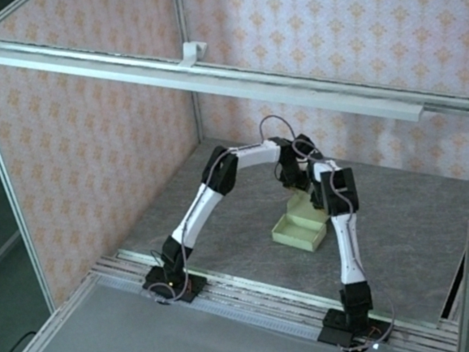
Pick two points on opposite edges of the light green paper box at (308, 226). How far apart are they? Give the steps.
Physical span: about 15.7 cm
Edge pixels: (285, 214), (324, 235)
Apparent span = sqrt((324 - 285)^2 + (235 - 214)^2) = 44 px
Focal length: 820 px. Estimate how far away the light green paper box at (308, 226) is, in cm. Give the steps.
Depth = focal length * physical span / apparent span = 820 * 15.7 / 44 = 292.6 cm
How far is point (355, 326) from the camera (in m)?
2.38
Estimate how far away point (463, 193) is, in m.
2.82
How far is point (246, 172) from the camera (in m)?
3.08
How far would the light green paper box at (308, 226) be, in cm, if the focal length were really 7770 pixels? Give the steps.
Depth = focal length * physical span / apparent span = 7770 * 15.7 / 44 = 2772.5 cm
